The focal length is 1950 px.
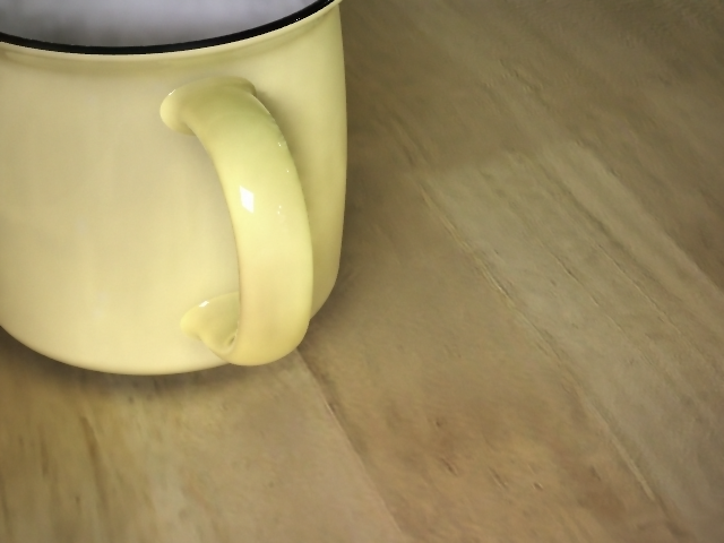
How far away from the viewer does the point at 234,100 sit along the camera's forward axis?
1.250 feet

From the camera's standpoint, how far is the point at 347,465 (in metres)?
0.407

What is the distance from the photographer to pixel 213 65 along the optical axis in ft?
1.270

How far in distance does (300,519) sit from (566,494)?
0.180 ft

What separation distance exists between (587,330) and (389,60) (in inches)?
5.69

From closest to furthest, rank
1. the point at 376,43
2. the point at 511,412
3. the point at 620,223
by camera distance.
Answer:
the point at 511,412 < the point at 620,223 < the point at 376,43

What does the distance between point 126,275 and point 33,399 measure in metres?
0.039

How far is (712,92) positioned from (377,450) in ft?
0.618

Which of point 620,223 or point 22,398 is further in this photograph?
point 620,223

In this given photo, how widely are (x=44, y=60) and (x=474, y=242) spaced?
0.454ft

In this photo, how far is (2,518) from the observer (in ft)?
1.289

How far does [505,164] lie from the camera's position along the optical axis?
0.514 m

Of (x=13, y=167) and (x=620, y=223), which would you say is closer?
(x=13, y=167)

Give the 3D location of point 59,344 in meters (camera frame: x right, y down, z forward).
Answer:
(-0.066, 0.016, 0.425)

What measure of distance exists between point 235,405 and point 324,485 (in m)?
0.034

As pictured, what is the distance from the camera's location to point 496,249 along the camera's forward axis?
478 mm

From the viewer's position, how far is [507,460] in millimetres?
409

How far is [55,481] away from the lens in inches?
15.86

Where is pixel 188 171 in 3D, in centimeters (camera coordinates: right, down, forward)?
(-3.5, -2.0, 39.7)

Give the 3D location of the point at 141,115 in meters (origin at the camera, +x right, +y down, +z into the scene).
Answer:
(-0.044, -0.031, 0.390)

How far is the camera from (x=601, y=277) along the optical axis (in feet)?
1.534

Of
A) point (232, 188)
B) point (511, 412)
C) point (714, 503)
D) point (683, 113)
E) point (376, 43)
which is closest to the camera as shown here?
point (232, 188)

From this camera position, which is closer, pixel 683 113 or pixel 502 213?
pixel 502 213
